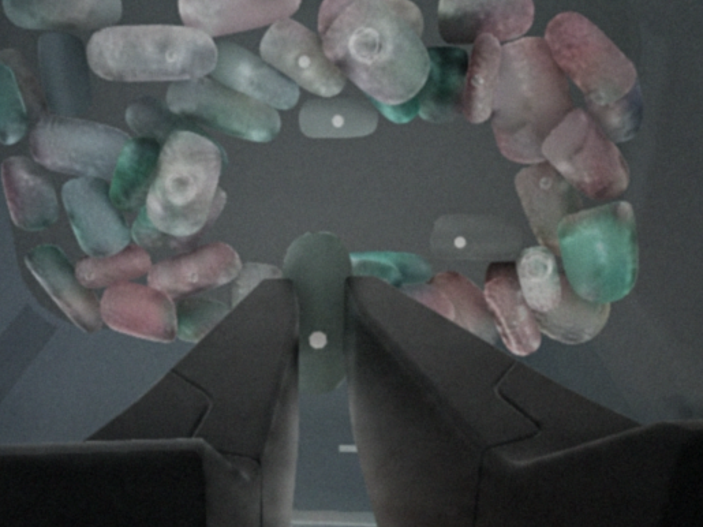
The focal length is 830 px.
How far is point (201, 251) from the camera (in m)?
0.185
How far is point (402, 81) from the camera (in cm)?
16.0
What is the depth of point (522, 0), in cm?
15.6
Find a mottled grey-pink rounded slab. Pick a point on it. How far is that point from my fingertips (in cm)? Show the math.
Where the fingertips would meet: at (313, 315), depth ≈ 11.3 cm
Mottled grey-pink rounded slab: at (464, 4), depth ≈ 15.7 cm
Forward = object depth − fingertip depth = 15.7 − 11.3 = 4.4 cm
Right of the fingertips ≈ 2.9 cm
Down from the fingertips ≈ -5.7 cm
Distance = √(forward² + right² + down²) = √(4.4² + 2.9² + (-5.7)²) = 7.8 cm
